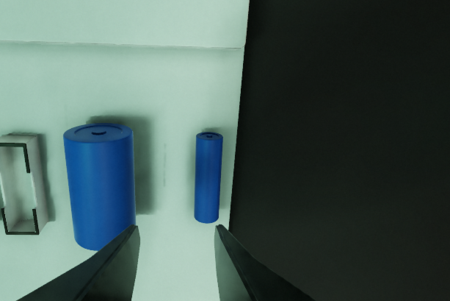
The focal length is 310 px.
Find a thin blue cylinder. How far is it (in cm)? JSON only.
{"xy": [212, 150], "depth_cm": 15.7}
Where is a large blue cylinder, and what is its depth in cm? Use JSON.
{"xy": [92, 154], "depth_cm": 13.6}
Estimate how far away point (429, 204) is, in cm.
19.6
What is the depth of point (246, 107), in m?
0.173
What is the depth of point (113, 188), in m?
0.144
